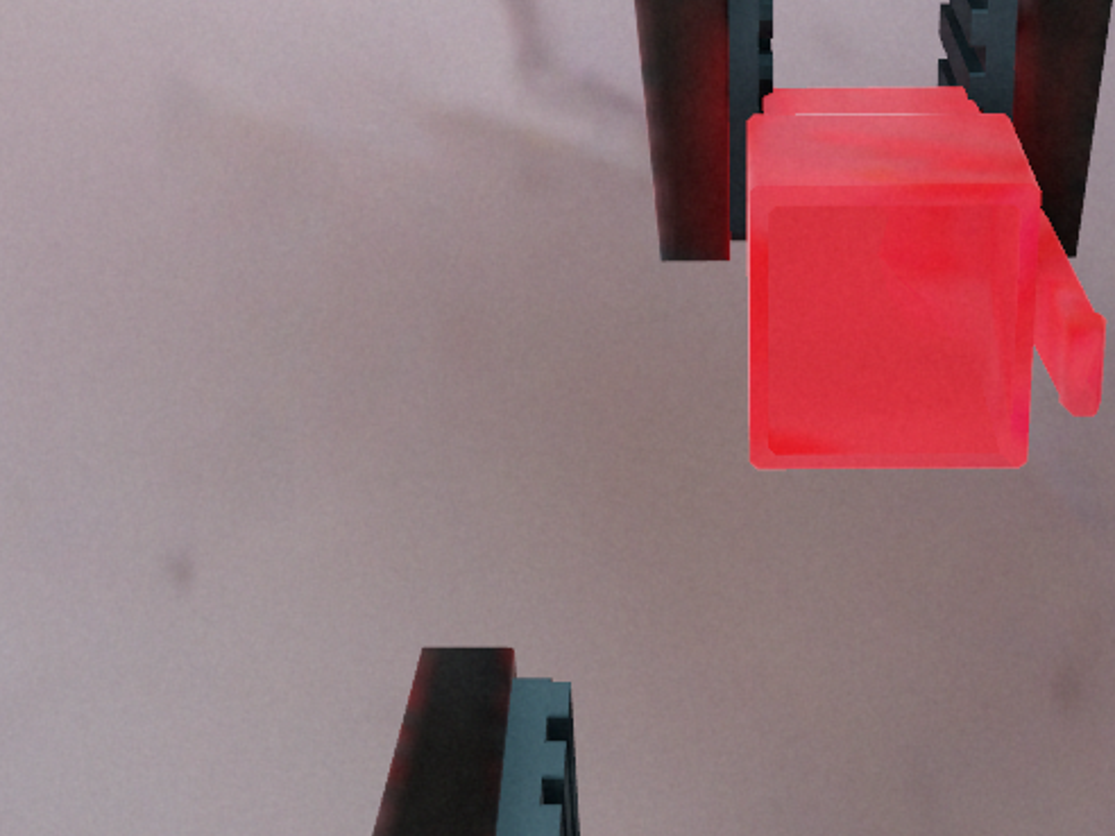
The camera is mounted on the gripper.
The photo places the loose red housing at (864, 343) at a depth of 15.1 cm.
From the image, the width of the loose red housing at (864, 343) is estimated at 1.9 cm.
